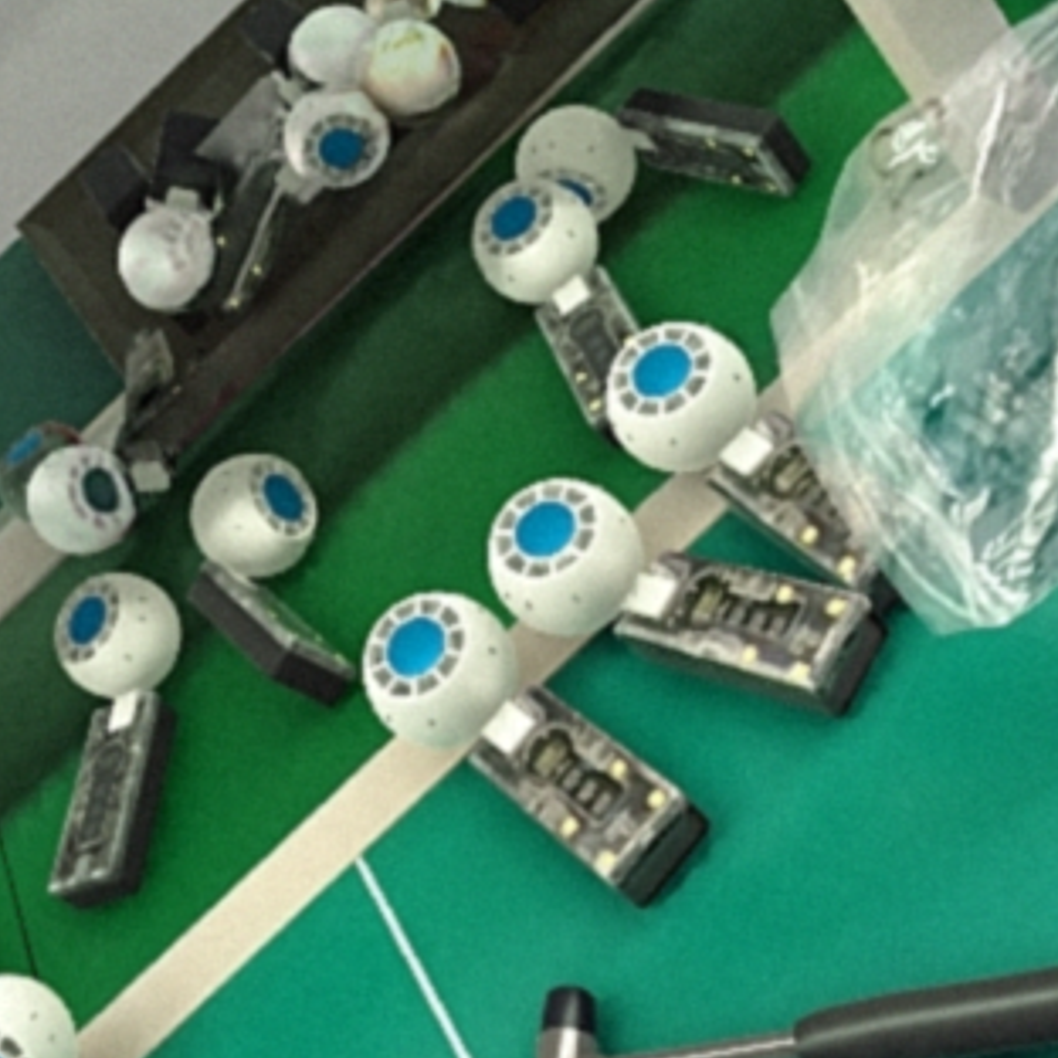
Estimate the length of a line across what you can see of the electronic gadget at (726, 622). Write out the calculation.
Actual size ~ 16.7 cm
Edge pixels: (491, 526), (864, 679)
Size in the image = sqrt((864 - 491)**2 + (679 - 526)**2) = 403 px
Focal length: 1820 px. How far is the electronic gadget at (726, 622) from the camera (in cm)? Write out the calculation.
Depth = focal length * actual size / size in the image = 1820 * 16.7 / 403 = 75.4 cm
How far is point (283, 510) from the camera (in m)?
0.947
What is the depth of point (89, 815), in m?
0.902
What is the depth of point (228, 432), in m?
1.108
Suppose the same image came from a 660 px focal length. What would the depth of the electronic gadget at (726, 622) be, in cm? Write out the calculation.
Depth = focal length * actual size / size in the image = 660 * 16.7 / 403 = 27.3 cm
